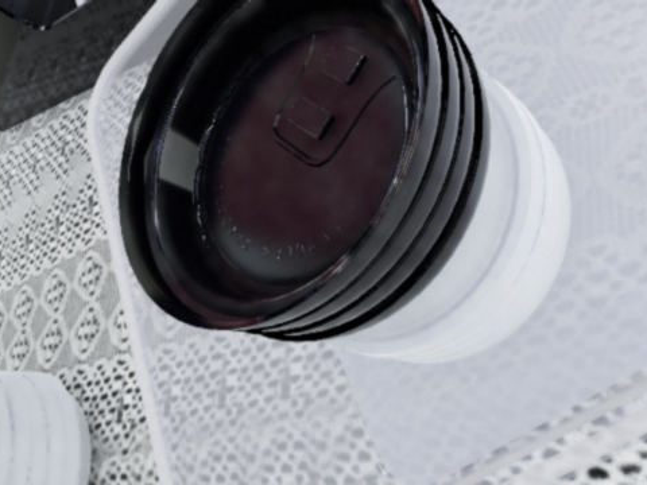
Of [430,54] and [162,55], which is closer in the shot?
[430,54]

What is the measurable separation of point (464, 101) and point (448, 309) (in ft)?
0.17

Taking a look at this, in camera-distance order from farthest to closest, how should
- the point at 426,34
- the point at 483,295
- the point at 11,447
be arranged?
the point at 11,447
the point at 483,295
the point at 426,34

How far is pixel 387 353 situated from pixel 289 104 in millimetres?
64

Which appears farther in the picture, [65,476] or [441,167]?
[65,476]

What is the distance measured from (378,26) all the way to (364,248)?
56mm

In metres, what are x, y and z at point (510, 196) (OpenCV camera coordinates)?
(0.042, -0.011, 0.134)

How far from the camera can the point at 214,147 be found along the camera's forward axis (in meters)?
0.15

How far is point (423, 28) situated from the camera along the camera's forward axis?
0.10 m

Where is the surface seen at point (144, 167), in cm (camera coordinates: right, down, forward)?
(-4.4, -1.9, 14.9)

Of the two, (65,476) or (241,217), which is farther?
(65,476)

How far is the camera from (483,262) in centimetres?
13.4

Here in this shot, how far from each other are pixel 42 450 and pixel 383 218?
0.654ft

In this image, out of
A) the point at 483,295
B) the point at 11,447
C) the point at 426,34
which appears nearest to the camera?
the point at 426,34

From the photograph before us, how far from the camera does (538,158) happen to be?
13.8 centimetres

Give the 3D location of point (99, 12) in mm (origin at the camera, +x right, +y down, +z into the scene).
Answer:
(-101, -103, 269)

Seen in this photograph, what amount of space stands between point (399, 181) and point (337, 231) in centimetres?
2.6

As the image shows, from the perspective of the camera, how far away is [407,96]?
0.381ft

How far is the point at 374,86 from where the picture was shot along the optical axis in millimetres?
122

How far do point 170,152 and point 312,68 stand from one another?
0.137 feet

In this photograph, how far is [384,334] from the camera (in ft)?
0.48

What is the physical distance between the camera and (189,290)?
128 millimetres

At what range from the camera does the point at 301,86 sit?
0.443ft
